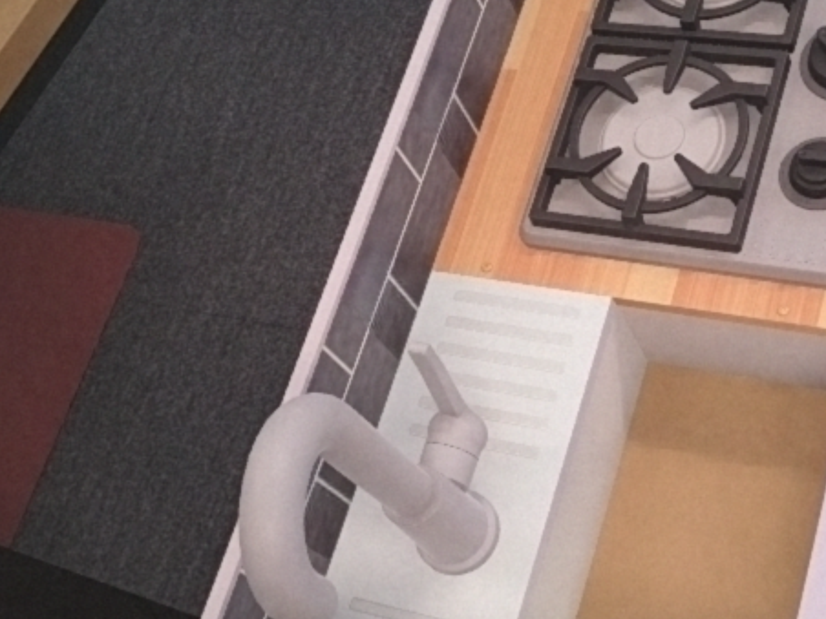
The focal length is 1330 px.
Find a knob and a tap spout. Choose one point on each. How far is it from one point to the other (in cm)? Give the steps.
Knob: at (814, 170), depth ≈ 75.9 cm
Tap spout: at (265, 504), depth ≈ 54.0 cm
Difference across the image ≈ 31.0 cm
Depth difference = 75.9 - 54.0 = 21.9 cm
Distance = sqrt(difference across the image^2 + depth difference^2) = sqrt(31.0^2 + 21.9^2) = 38.0 cm
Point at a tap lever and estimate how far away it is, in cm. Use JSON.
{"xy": [455, 426], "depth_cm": 71.8}
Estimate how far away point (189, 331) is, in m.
1.520
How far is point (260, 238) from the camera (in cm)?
154.7
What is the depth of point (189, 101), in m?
1.664
